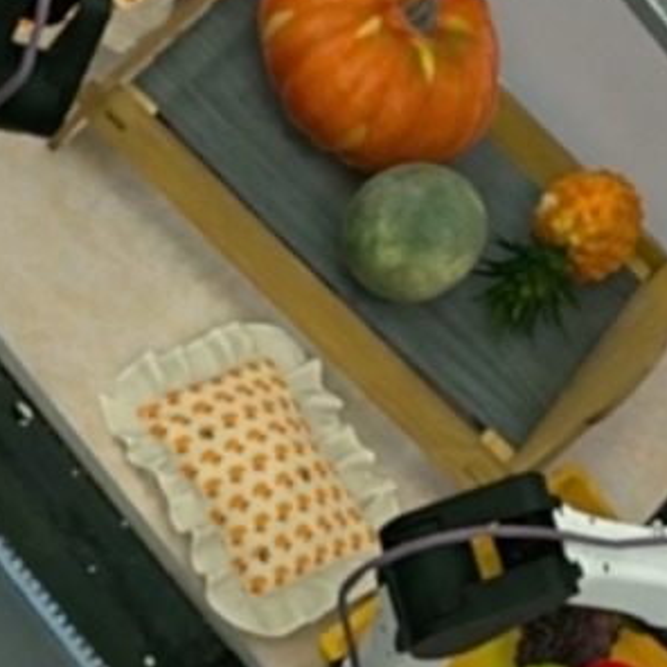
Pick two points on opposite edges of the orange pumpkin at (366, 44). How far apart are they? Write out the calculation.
True size ≈ 21.3 cm
Edge pixels: (265, 58), (495, 27)
Size in pixels = √((495 − 265)² + (58 − 27)²) = 232 px
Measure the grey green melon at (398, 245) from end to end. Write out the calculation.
True size ≈ 12.4 cm
Edge pixels: (362, 282), (464, 180)
Size in pixels = √((464 − 362)² + (282 − 180)²) = 144 px
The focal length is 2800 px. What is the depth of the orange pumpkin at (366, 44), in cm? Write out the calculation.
Distance = focal length × true size ÷ size in pixels = 2800 × 21.3 ÷ 232 = 257.1 cm
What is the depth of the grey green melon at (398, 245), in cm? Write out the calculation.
Distance = focal length × true size ÷ size in pixels = 2800 × 12.4 ÷ 144 = 241.1 cm
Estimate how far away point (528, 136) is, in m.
2.64
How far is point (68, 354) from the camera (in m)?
2.32
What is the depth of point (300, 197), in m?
2.46
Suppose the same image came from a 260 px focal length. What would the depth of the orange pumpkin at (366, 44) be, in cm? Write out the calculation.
Distance = focal length × true size ÷ size in pixels = 260 × 21.3 ÷ 232 = 23.9 cm
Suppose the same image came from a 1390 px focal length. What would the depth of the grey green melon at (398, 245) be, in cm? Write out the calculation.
Distance = focal length × true size ÷ size in pixels = 1390 × 12.4 ÷ 144 = 119.7 cm
